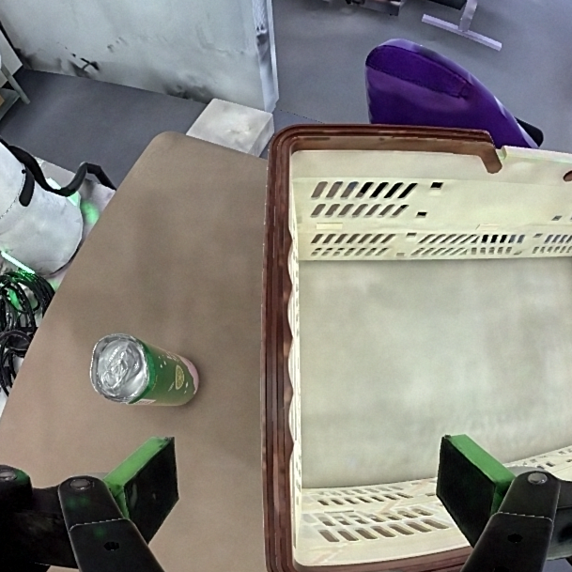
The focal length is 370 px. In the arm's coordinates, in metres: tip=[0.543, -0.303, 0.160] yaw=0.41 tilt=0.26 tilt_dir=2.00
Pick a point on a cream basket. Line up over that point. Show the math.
Cream basket: at (351, 347)
Spot straight below the gripper: (306, 421)
Gap right in the image ≈ 0.045 m
Gap up in the image ≈ 0.074 m
Image right, in the arm's axes = (cos(yaw), sin(yaw)) = (cos(0.41), sin(0.41)) = (0.917, 0.399)
Image up, in the arm's axes = (-sin(yaw), cos(yaw)) = (-0.399, 0.917)
Move = gap right · image right + gap up · image up = 0.045 · (0.917, 0.399) + 0.074 · (-0.399, 0.917) = (0.012, 0.086) m
Target = tip + move = (0.543, -0.303) + (0.012, 0.086) = (0.555, -0.217) m
Distance to move = √(0.012² + 0.086²) = 0.087 m
Lined up before the move (within 0.02 m)? 0.087 ≥ 0.02, so no
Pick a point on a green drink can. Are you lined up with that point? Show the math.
Green drink can: at (129, 360)
Spot straight below the gripper: (306, 421)
Gap right in the image ≈ -0.128 m
Gap up in the image ≈ 0.042 m
Image right, in the arm's axes = (cos(yaw), sin(yaw)) = (cos(0.41), sin(0.41)) = (0.917, 0.399)
Image up, in the arm's axes = (-sin(yaw), cos(yaw)) = (-0.399, 0.917)
Move = gap right · image right + gap up · image up = -0.128 · (0.917, 0.399) + 0.042 · (-0.399, 0.917) = (-0.134, -0.013) m
Target = tip + move = (0.543, -0.303) + (-0.134, -0.013) = (0.409, -0.316) m
Distance to move = √((-0.134)² + (-0.013)²) = 0.135 m
Lined up (within 0.02 m)? 0.135 ≥ 0.02, so no
